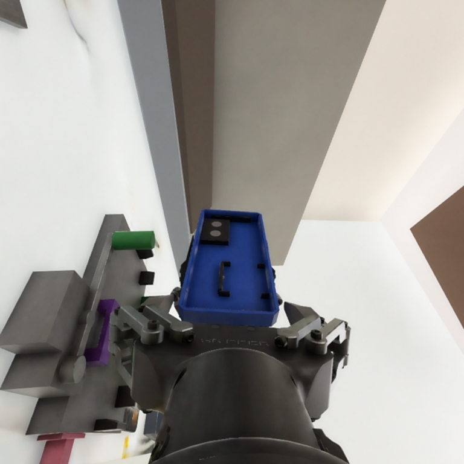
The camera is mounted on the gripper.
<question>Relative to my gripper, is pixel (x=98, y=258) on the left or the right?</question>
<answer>Left</answer>
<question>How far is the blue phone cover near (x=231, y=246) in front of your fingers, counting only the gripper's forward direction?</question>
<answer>64 millimeters</answer>
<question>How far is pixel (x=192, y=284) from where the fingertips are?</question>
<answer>38 millimeters</answer>
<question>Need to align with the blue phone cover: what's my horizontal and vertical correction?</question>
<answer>Right 4 millimeters, up 43 millimeters</answer>
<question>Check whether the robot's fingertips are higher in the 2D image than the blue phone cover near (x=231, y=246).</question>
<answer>No</answer>
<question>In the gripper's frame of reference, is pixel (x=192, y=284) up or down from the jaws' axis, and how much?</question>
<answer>Up 11 millimeters</answer>
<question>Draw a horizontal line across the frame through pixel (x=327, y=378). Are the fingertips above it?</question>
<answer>Yes</answer>
